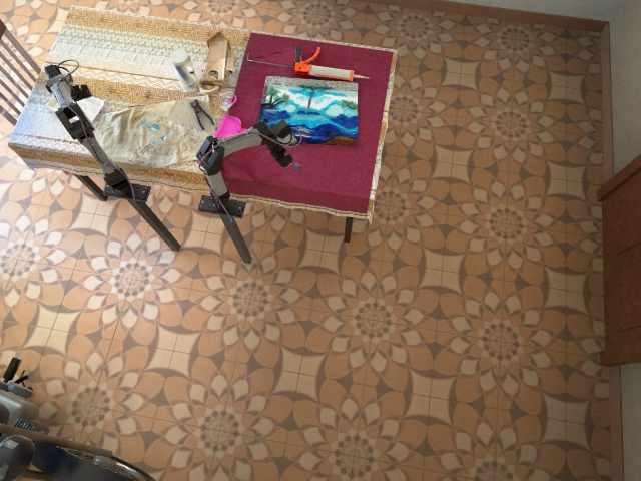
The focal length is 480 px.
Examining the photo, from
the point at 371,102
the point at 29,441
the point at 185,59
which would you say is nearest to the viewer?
the point at 29,441

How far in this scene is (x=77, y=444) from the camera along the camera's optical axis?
2.125 meters

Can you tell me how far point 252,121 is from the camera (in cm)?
236.7

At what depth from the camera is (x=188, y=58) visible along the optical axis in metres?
2.273

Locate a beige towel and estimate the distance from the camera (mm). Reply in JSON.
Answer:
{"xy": [131, 151], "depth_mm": 2309}

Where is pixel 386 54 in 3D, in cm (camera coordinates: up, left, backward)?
(97.4, -34.4, -250.1)

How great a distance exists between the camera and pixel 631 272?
8.503ft

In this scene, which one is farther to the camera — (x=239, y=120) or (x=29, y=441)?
(x=239, y=120)

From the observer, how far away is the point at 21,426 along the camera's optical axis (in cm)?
218.5

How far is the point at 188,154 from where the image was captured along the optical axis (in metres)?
2.302

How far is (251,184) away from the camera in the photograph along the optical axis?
227.9 centimetres

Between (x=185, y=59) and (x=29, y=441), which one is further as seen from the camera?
(x=185, y=59)

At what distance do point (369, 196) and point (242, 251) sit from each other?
87.5cm

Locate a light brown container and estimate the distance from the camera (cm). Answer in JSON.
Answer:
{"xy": [219, 64], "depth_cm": 242.5}

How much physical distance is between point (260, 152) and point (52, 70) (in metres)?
0.944

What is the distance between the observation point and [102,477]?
78.94 inches

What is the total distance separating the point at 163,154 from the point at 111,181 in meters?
0.298

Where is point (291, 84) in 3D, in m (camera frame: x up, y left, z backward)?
(0.794, 0.145, -2.432)

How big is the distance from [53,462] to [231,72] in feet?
6.438
